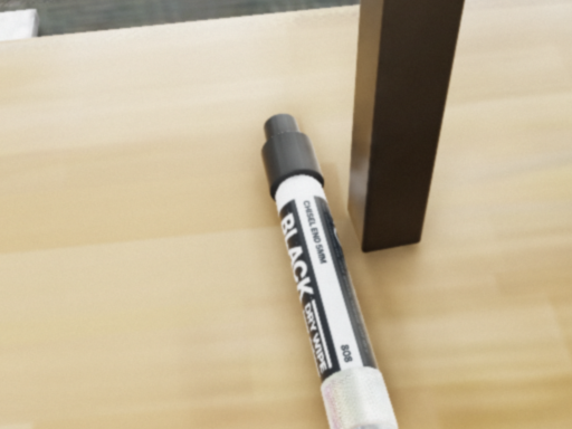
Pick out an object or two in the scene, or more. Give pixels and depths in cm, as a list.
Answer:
- black marker (341, 345): 23.6 cm

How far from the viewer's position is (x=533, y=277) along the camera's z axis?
27.1 cm

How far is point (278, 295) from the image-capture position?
26.9cm

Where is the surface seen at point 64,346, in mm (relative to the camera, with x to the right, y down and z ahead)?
(-71, 43, 258)

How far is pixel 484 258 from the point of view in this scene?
0.907 ft

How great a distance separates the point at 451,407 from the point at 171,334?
0.088 metres

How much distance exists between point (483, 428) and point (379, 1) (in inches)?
4.87

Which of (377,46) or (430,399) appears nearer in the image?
(377,46)

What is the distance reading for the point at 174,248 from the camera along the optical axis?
281 mm

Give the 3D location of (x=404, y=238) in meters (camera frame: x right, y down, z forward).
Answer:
(0.039, 0.008, 0.275)

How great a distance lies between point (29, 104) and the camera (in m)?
0.329

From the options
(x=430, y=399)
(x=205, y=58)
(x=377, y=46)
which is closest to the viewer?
(x=377, y=46)

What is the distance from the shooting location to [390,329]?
0.260m

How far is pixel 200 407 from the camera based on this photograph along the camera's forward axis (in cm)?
24.4

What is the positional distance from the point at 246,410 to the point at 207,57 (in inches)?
6.34

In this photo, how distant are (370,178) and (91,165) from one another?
11.6cm

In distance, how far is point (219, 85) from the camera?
33.2 centimetres

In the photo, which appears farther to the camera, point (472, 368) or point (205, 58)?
point (205, 58)
